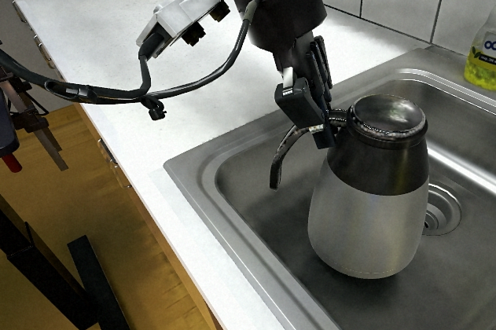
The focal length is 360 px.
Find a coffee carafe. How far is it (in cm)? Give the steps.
Pixel: (369, 220)
Edge pixels: (315, 184), (427, 204)
Size in the image = sqrt((427 - 315)**2 + (204 - 184)**2) = 114 px
Real size ~ 13.0 cm
Distance = focal length * real size / size in the image = 360 * 13.0 / 114 = 41.1 cm
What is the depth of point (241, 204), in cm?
55.1
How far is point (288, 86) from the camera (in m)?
0.310
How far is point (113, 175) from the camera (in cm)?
175.2
